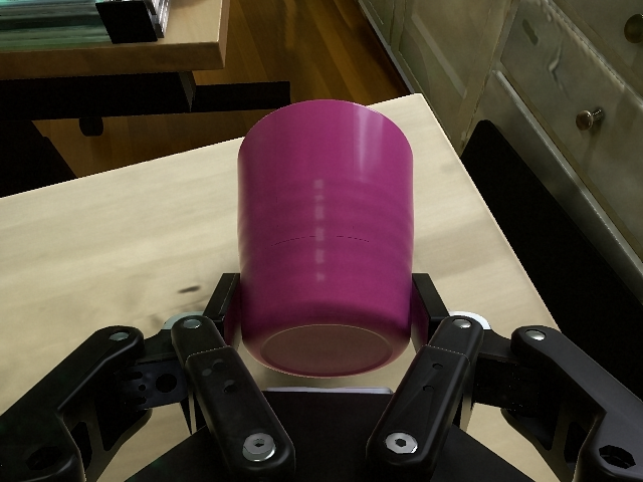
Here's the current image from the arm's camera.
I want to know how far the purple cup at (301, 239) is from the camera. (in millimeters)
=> 158 millimetres
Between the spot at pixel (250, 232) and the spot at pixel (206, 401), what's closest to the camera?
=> the spot at pixel (206, 401)
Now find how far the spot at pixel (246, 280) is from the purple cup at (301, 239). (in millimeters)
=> 25 millimetres
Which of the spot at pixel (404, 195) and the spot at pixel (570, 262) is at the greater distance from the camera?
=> the spot at pixel (570, 262)
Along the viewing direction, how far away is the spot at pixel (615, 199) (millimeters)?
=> 692 millimetres
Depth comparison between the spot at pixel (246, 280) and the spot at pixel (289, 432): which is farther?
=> the spot at pixel (246, 280)
